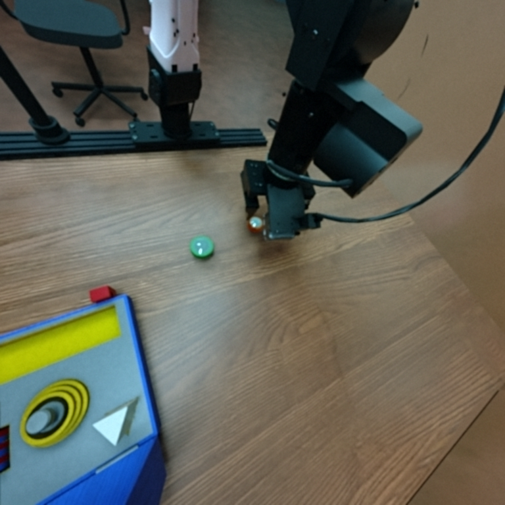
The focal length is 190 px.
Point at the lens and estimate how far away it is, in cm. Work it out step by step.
Position in the image: (199, 242)
Edges: (190, 247), (212, 247)
Span in the image = 212 − 190 = 22 px
True span ≈ 3.9 cm
Distance = focal length × true span / span in the image = 190 × 3.9 / 22 = 33.7 cm
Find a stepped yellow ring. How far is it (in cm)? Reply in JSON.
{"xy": [62, 383], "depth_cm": 21.5}
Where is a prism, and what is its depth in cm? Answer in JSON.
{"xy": [115, 419], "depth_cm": 19.2}
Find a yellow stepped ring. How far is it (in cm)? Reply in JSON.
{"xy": [71, 388], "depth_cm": 21.1}
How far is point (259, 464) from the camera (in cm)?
24.9
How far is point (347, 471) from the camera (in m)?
0.27
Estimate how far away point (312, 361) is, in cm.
32.1
